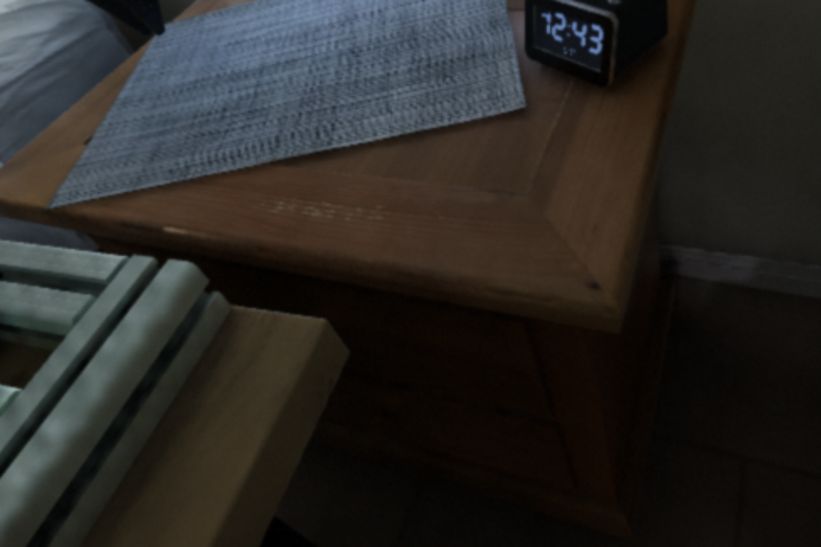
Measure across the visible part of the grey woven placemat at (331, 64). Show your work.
Actual size: about 44.4 cm
Edge pixels: (107, 111), (511, 27)
Apparent size = sqrt((511 - 107)^2 + (111 - 27)^2) = 413 px
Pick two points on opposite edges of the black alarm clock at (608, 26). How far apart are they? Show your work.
Actual size: about 12.4 cm
Edge pixels: (524, 6), (662, 39)
Apparent size = sqrt((662 - 524)^2 + (39 - 6)^2) = 142 px
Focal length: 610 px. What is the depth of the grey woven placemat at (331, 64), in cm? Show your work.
Depth = focal length * actual size / apparent size = 610 * 44.4 / 413 = 65.6 cm
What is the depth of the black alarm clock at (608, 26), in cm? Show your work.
Depth = focal length * actual size / apparent size = 610 * 12.4 / 142 = 53.3 cm
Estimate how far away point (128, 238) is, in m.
0.539
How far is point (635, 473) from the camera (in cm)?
80.5
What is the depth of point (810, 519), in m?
0.819
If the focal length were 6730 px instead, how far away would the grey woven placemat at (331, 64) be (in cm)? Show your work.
Depth = focal length * actual size / apparent size = 6730 * 44.4 / 413 = 723.5 cm
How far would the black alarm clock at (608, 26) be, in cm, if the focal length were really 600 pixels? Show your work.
Depth = focal length * actual size / apparent size = 600 * 12.4 / 142 = 52.4 cm
